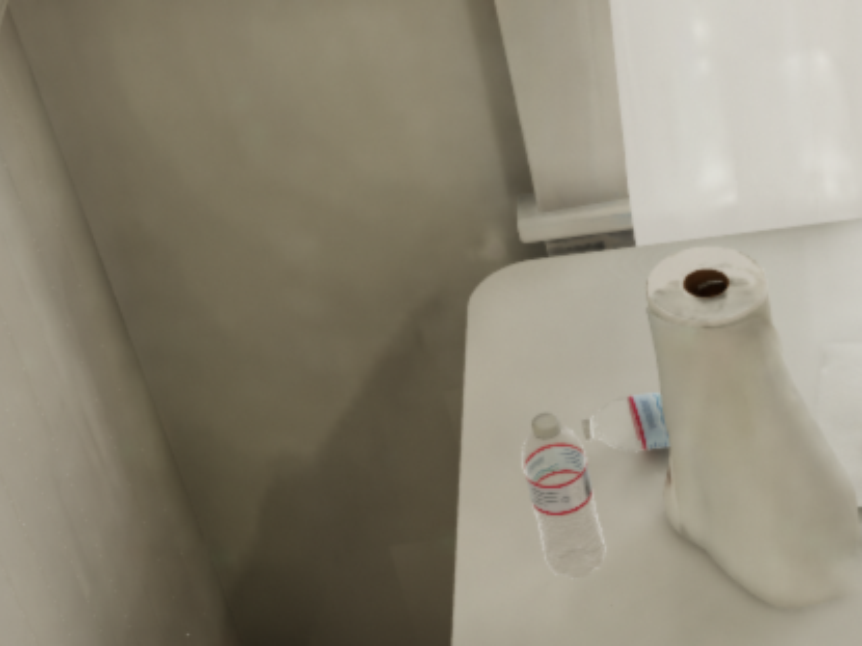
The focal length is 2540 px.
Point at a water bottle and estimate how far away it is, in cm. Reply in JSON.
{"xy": [561, 480], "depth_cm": 253.3}
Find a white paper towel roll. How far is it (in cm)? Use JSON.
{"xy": [806, 539], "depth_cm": 256.2}
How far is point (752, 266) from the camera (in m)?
2.503
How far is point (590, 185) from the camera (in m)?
3.034
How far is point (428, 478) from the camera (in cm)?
339.2
